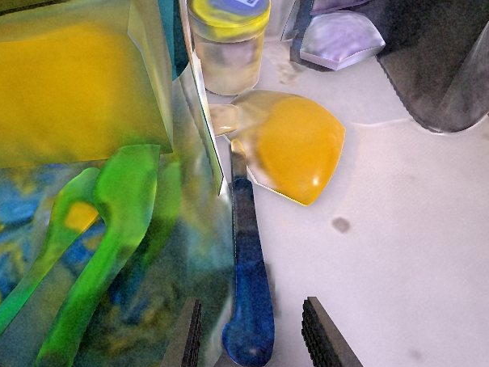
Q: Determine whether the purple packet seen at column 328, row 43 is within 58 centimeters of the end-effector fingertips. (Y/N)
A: Y
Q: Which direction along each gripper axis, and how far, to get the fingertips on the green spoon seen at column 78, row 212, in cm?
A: 13.6 to the left, 3.4 up, 8.6 forward
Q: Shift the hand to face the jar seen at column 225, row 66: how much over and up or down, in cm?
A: 1.6 to the left, 16.4 up
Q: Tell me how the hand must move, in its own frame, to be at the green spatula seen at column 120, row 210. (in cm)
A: 9.6 to the left, 3.8 up, 7.3 forward
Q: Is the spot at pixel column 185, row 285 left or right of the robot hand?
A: left
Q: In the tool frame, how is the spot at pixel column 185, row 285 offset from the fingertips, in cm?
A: 4.5 to the left, 1.5 down, 5.6 forward
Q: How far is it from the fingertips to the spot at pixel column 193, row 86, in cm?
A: 23.2
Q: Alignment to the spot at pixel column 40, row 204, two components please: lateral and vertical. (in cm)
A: 17.5 to the left, 3.8 up
